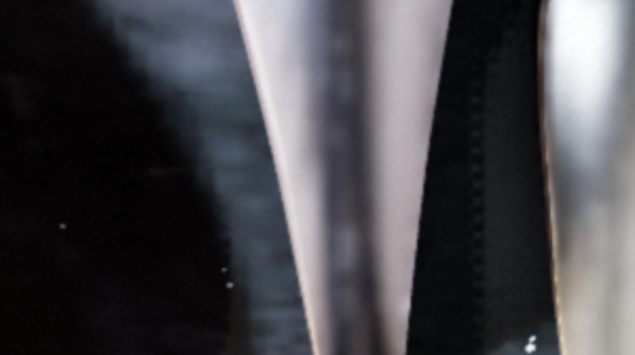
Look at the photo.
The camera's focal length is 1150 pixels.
The surface at (49, 157) from the surface at (625, 191), distance?
A: 14.2 inches
B: 7.3 inches
C: 3.8 inches
D: 1.9 inches
Answer:
D
The surface at (418, 353) from the surface at (79, 60), distance?
A: 1.3 inches
B: 1.9 inches
Answer:
B
The surface at (430, 318) from the surface at (121, 326), distance?
A: 1.3 inches
B: 2.6 inches
C: 5.3 inches
Answer:
A
What's the range from the camera to the surface at (430, 318)?
A: 4.5 inches
B: 2.5 inches
Answer:
A
What's the depth to the surface at (79, 60)?
A: 25.1 inches
B: 7.0 inches
C: 3.7 inches
D: 13.2 inches
Answer:
C
Of the surface at (121, 326) and the surface at (625, 191), which is a longer way from the camera?
A: the surface at (121, 326)
B: the surface at (625, 191)
Answer:
A
What depth would a depth sensor at the camera report for the surface at (418, 353)?
A: 4.7 inches
B: 2.6 inches
C: 1.4 inches
Answer:
A
Can you tell how far the surface at (49, 157) is from the camera?
A: 8.9 inches
B: 6.0 inches
C: 4.0 inches
D: 2.7 inches
Answer:
C
